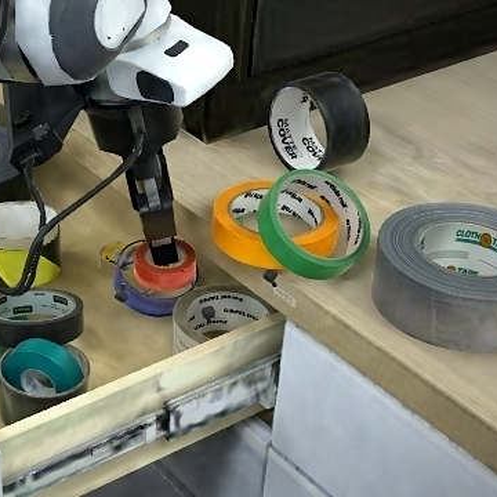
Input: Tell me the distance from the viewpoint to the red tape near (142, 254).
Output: Approximately 1047 mm.
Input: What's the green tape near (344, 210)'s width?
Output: Approximately 90 mm.
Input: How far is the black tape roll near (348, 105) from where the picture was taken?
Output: Approximately 1087 mm.
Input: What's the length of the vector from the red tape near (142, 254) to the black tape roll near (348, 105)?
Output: Approximately 232 mm.
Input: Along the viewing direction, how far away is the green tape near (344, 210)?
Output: Approximately 1016 mm.
